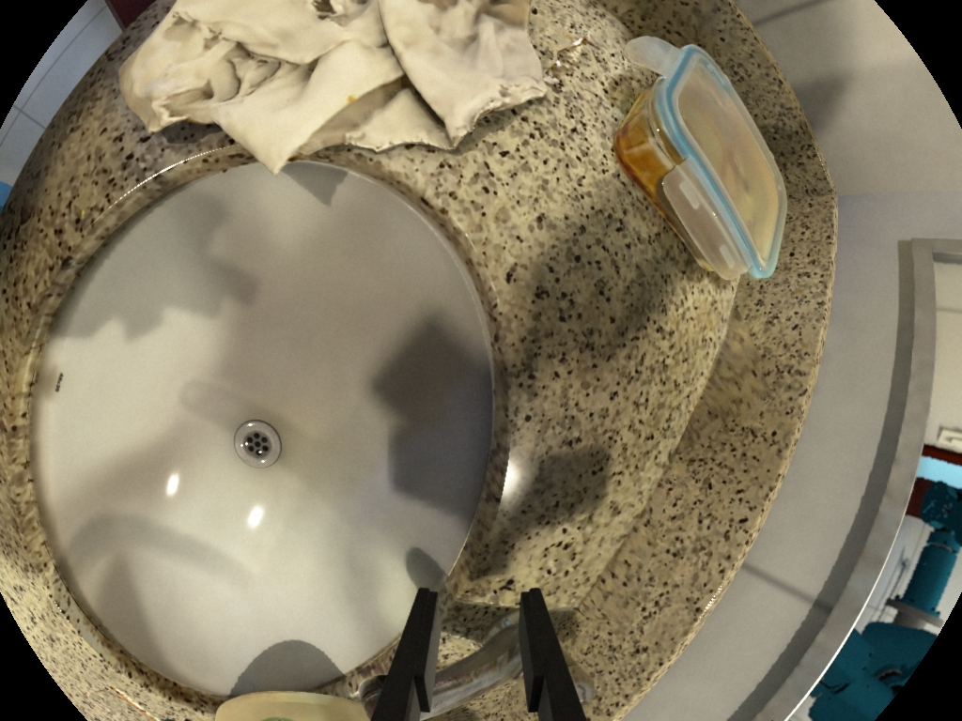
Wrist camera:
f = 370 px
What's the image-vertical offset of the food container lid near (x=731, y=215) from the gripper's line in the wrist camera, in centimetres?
Up 18.5 cm
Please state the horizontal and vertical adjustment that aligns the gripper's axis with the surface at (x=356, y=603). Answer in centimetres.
Left 11.3 cm, down 13.7 cm
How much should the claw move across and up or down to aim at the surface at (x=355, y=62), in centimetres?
Left 6.1 cm, up 23.9 cm
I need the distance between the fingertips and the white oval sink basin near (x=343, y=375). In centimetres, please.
24.6 cm
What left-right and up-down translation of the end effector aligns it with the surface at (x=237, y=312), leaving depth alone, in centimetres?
Left 20.3 cm, up 12.4 cm
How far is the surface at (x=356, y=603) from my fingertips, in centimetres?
23.1 cm
